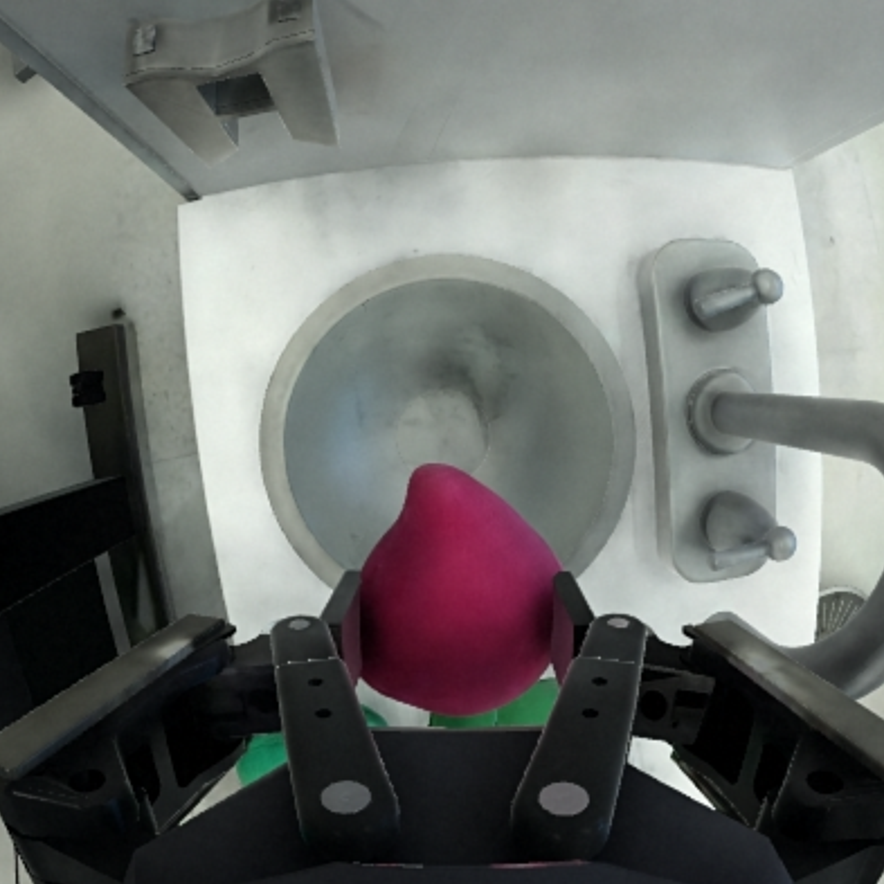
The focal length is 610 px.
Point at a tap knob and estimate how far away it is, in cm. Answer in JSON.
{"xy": [729, 513], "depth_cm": 24.1}
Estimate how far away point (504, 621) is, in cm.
14.2
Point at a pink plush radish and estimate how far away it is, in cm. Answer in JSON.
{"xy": [459, 628], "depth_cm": 14.0}
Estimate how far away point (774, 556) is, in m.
0.214
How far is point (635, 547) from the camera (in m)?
0.277
